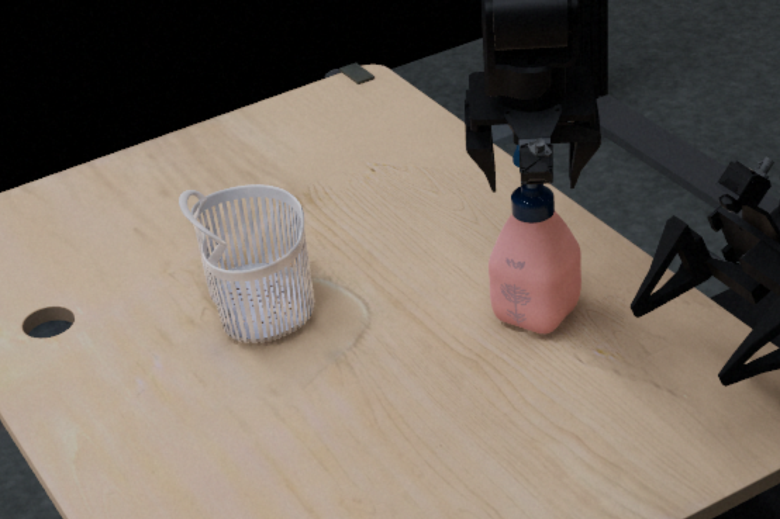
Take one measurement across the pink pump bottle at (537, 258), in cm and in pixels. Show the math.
True span ≈ 8.3 cm
Endpoints: (488, 258), (581, 258)
Span in pixels = 581 - 488 = 93 px
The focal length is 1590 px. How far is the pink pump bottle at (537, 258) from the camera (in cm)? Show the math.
Distance from the camera = focal length · true span / span in pixels = 1590 · 8.3 / 93 = 141.9 cm
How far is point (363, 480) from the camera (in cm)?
129.3
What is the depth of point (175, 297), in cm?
152.5
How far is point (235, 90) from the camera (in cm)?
299.3
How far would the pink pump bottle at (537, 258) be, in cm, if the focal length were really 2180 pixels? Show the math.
Distance from the camera = focal length · true span / span in pixels = 2180 · 8.3 / 93 = 194.6 cm
